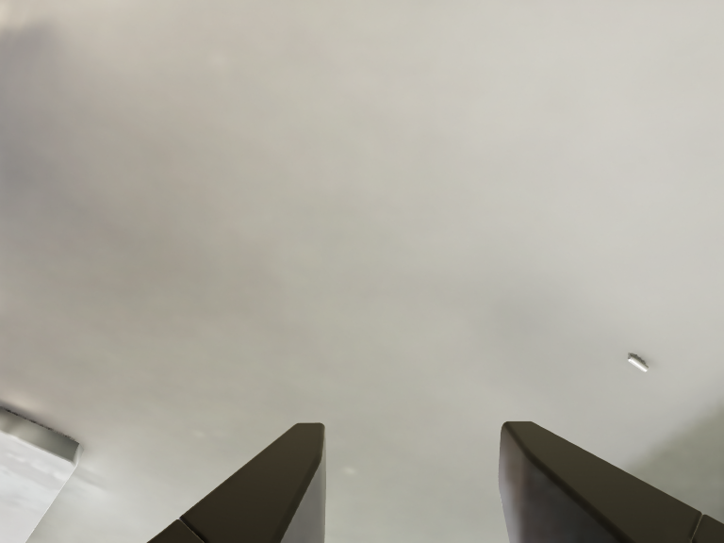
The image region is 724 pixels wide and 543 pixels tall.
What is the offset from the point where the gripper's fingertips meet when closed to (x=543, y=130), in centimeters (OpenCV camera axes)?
(5.0, -7.1, 13.3)

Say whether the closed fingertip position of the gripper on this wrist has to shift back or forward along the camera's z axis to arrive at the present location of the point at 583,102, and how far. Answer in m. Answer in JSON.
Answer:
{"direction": "forward", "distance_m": 0.124}

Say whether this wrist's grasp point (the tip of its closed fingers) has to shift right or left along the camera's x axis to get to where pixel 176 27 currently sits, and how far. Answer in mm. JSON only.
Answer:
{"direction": "left", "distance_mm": 63}

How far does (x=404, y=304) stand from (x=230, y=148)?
0.09 meters

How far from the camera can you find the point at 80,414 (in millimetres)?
379

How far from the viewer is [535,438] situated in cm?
9.7

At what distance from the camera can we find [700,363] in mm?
303

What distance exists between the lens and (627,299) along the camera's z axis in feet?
0.93

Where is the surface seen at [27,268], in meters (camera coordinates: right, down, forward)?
(-0.137, -0.001, 0.312)

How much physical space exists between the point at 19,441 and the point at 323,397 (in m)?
0.16

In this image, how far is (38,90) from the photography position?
0.25 meters

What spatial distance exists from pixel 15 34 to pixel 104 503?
0.951 ft

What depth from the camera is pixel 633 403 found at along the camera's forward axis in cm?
32.4

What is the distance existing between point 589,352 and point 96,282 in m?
0.20

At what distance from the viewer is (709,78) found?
223 millimetres

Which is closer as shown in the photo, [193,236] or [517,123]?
[517,123]

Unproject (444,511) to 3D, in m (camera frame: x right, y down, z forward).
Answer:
(0.043, 0.126, 0.400)

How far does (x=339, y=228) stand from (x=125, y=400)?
6.22 inches

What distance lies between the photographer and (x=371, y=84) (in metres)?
0.24

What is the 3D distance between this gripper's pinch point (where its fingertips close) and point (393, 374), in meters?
0.22

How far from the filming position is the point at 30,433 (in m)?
0.39

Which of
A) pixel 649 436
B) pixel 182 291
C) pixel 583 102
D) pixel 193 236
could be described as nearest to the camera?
pixel 583 102

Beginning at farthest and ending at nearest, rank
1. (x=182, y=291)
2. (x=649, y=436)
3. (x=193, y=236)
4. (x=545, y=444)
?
1. (x=649, y=436)
2. (x=182, y=291)
3. (x=193, y=236)
4. (x=545, y=444)

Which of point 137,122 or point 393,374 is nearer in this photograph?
point 137,122

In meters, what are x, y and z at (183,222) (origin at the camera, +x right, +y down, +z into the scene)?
(-0.067, -0.018, 0.285)

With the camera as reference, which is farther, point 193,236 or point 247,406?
point 247,406

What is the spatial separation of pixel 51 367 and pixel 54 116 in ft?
0.47
